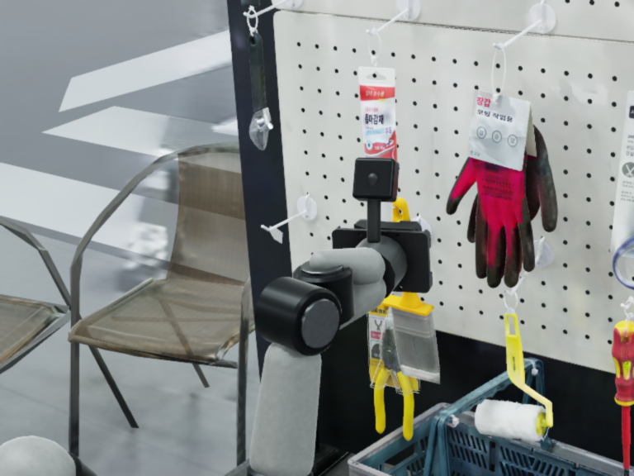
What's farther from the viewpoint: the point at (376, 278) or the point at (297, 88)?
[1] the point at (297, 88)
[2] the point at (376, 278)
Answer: [1]
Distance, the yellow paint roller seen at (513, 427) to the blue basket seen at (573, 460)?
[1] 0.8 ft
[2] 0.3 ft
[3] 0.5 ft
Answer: [3]
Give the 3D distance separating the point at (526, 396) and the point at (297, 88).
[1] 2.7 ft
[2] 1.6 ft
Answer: [2]
